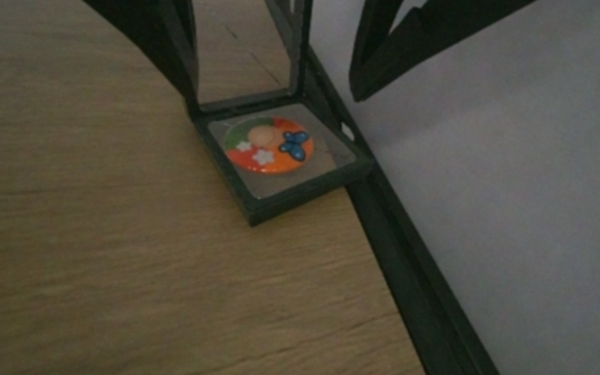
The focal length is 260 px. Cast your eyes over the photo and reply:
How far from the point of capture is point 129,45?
212 mm

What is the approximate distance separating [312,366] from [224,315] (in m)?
0.033

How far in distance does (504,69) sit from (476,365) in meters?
0.140

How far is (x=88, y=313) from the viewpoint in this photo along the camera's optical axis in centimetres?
9.1

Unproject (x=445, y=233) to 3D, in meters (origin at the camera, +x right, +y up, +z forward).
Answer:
(0.094, -0.029, 0.154)

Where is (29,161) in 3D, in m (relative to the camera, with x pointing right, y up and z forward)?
(-0.115, 0.012, 0.130)

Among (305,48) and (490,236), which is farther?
(305,48)

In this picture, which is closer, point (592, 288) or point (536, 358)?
point (592, 288)

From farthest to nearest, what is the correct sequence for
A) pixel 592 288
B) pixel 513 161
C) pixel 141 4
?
pixel 513 161, pixel 592 288, pixel 141 4

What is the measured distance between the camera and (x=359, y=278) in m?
0.102

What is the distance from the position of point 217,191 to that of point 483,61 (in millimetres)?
141

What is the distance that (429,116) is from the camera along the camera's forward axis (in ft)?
0.506

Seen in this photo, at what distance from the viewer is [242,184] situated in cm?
11.6

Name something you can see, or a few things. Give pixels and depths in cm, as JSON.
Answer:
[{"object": "orange brooch", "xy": [280, 150], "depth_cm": 12.6}]

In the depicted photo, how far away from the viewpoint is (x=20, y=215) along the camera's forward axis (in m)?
0.112

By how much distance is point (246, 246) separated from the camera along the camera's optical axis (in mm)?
108

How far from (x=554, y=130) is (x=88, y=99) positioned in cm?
23.0

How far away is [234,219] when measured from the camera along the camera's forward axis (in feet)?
0.382
